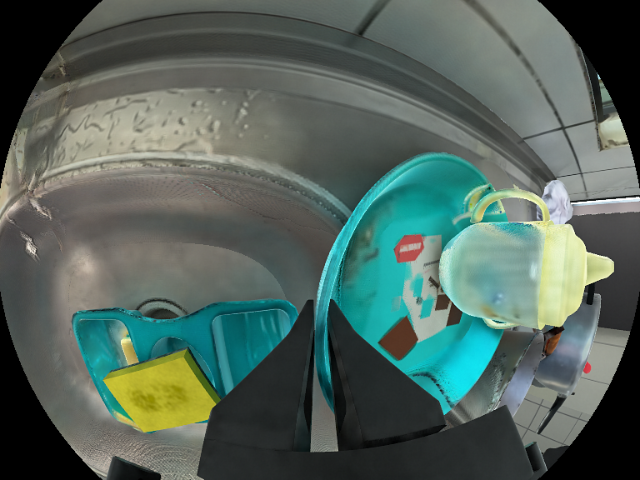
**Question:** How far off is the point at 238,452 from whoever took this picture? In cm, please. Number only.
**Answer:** 2.7

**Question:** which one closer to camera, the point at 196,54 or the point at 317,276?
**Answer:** point at 196,54

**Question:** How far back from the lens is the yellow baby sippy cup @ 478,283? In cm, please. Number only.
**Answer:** 11.4

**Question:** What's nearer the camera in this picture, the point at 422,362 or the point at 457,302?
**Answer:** point at 457,302

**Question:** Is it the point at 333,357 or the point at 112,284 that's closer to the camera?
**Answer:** point at 333,357

